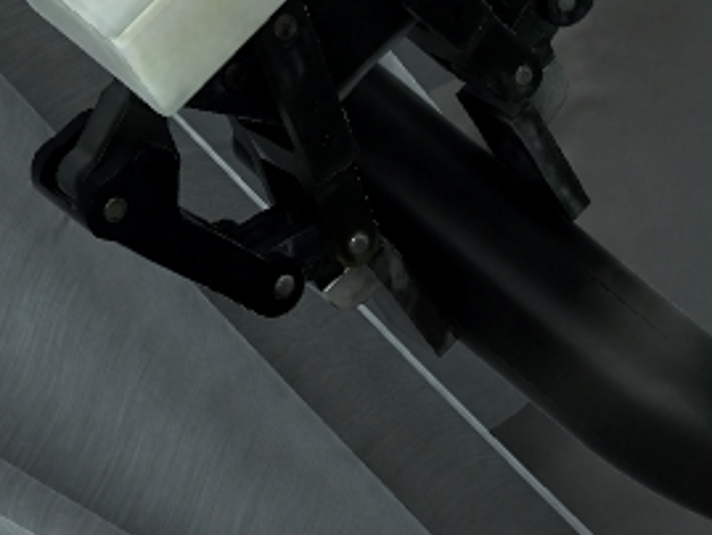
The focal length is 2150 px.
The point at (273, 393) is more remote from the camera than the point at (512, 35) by seventy-three centimetres.
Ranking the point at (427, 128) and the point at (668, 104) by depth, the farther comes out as the point at (668, 104).
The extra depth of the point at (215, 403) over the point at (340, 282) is sixty-seven centimetres.
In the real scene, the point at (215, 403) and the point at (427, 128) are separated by sixty-six centimetres, point to point.
